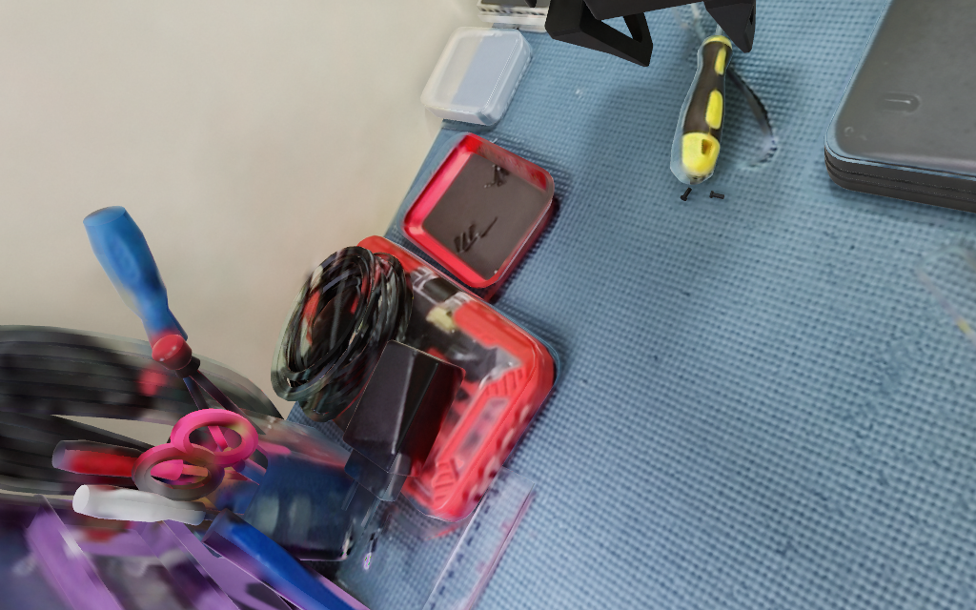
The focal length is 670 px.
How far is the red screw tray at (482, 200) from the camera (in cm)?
42.8
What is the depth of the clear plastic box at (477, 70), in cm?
45.5
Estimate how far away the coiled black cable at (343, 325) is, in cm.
40.4
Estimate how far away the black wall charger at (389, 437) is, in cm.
37.4
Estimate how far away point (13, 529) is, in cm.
34.3
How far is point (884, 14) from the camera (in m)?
0.314
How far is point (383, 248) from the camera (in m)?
0.451
